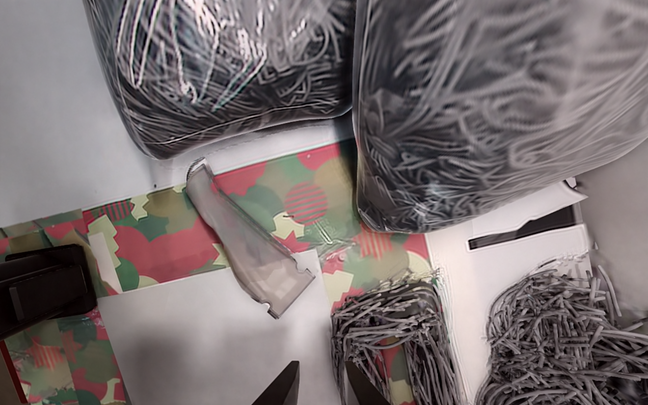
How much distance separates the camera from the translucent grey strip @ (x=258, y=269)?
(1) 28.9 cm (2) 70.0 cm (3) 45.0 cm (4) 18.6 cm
4

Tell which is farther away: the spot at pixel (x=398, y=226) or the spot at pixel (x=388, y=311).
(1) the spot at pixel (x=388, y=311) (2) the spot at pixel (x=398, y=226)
1

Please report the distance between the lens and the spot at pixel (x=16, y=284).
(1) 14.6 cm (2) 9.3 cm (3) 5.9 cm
1

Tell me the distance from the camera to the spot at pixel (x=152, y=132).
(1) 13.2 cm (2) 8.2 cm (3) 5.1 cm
1

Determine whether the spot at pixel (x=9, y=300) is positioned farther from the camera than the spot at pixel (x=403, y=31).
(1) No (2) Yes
2

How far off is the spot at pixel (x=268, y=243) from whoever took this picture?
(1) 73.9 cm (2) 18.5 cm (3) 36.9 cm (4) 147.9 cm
2

